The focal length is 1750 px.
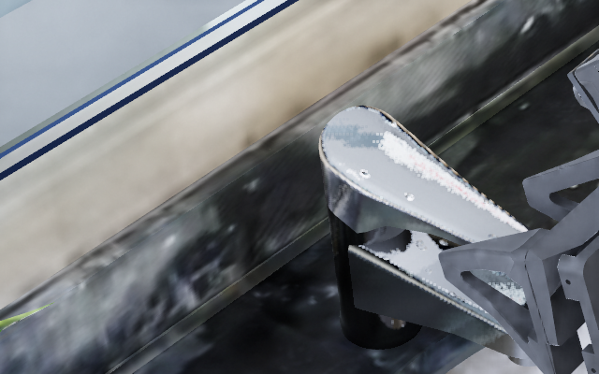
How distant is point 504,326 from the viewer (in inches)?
30.41

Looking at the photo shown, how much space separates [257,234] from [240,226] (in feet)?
0.055

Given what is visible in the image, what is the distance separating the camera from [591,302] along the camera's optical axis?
27.89 inches

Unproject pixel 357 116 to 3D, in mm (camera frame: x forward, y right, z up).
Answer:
(856, 28, 34)

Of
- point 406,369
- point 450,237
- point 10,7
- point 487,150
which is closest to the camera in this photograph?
point 10,7

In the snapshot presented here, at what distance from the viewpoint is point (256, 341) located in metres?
0.922

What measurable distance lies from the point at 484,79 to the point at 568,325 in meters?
0.332

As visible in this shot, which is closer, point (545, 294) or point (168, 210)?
point (545, 294)

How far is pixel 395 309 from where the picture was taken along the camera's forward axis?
0.869 meters

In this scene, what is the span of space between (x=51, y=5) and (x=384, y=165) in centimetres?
19.4

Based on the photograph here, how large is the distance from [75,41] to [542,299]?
0.733 ft

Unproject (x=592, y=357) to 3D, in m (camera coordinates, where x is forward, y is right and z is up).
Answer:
(0.726, 0.121, -0.071)

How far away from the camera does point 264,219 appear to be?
95.0 centimetres

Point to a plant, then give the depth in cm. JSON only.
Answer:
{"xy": [7, 323], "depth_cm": 44.1}

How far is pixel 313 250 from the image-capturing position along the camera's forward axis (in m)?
0.976

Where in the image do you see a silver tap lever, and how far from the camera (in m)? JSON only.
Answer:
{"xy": [355, 155], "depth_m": 0.840}

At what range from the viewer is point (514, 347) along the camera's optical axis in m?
0.817

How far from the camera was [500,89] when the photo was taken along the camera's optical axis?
3.482 feet

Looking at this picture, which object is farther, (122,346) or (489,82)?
(489,82)
